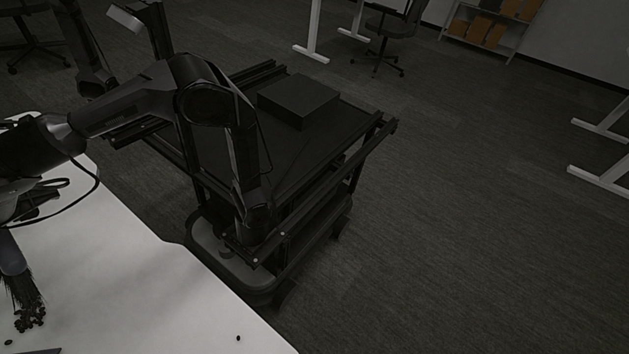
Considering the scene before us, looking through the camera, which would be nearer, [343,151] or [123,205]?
[123,205]

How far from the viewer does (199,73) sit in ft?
1.143

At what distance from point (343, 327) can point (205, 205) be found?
87.6cm

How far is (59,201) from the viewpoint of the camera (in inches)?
29.13

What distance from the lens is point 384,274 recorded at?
152.2cm

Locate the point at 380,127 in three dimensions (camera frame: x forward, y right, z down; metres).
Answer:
(1.204, 0.282, -0.210)

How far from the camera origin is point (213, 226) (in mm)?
1377

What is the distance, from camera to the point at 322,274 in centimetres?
147.8

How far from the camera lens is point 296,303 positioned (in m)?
1.362

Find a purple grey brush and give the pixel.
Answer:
(17,283)

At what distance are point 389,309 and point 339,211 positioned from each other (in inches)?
21.49

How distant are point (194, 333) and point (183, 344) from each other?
0.026m

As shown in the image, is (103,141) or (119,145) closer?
(119,145)

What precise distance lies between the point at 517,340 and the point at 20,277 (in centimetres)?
183.0

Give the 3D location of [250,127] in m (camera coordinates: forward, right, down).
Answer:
(0.443, -0.100, -0.078)

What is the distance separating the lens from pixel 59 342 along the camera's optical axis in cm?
53.4

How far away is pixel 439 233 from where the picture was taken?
1761 millimetres

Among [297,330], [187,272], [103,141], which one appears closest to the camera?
[187,272]
